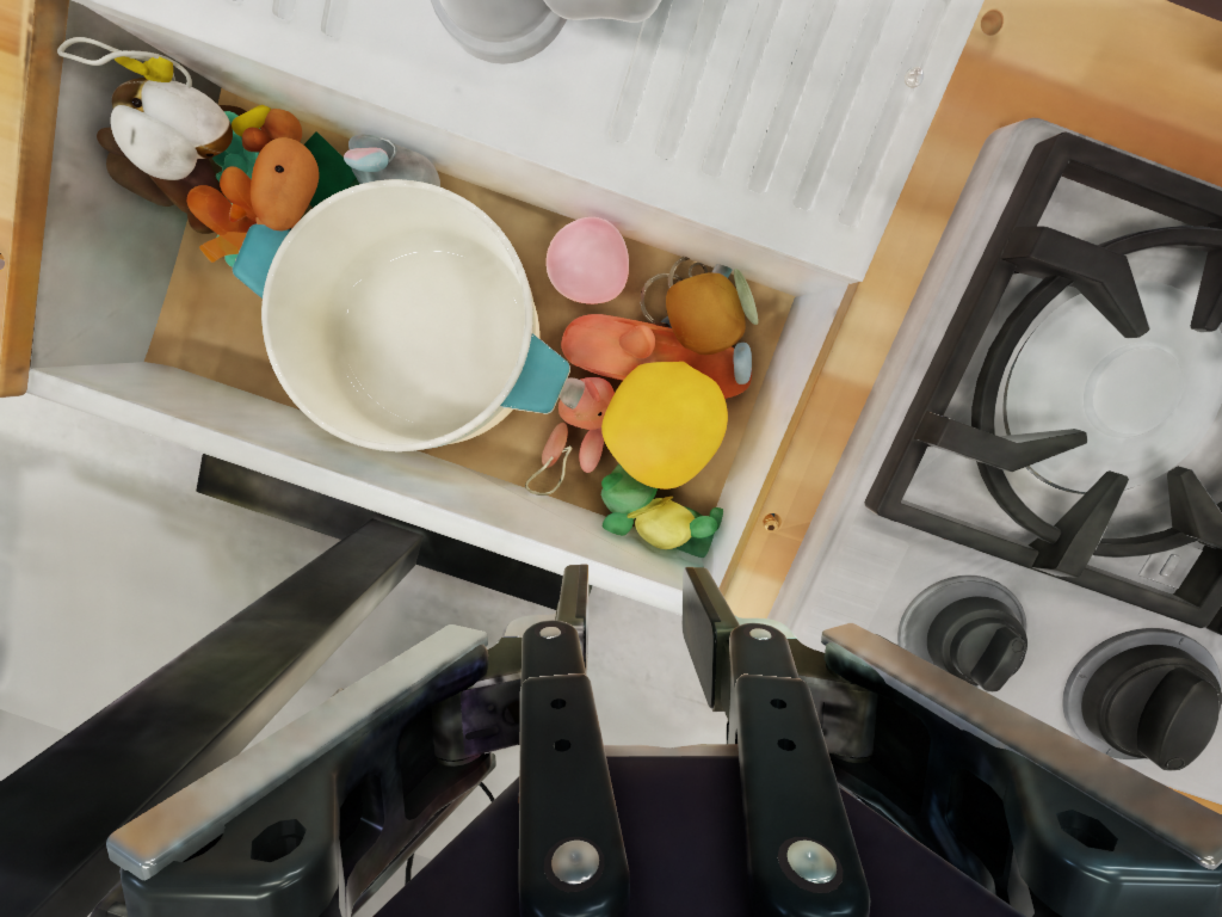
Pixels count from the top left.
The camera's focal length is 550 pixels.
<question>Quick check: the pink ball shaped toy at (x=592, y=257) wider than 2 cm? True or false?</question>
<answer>true</answer>
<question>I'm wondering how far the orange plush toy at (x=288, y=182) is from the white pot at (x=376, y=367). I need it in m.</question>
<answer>0.096 m</answer>
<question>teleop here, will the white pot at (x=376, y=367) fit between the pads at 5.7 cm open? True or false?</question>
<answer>false</answer>
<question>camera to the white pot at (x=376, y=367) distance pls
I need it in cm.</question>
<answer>30.6 cm</answer>
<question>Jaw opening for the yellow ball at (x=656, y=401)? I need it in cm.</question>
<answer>5.8 cm</answer>
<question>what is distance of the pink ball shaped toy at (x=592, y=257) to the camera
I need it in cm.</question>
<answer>26.0 cm</answer>
